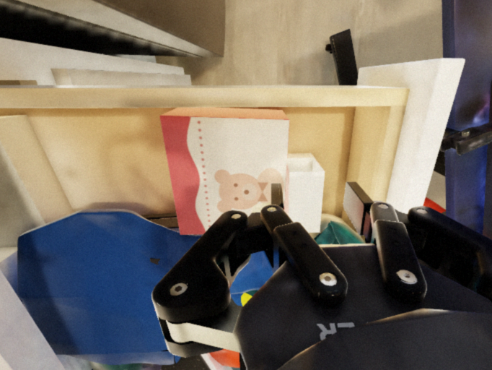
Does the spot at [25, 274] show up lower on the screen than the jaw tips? yes
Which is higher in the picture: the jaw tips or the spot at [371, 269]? the jaw tips
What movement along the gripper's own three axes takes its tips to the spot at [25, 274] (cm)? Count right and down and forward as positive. [-30.6, +12.0, +6.1]
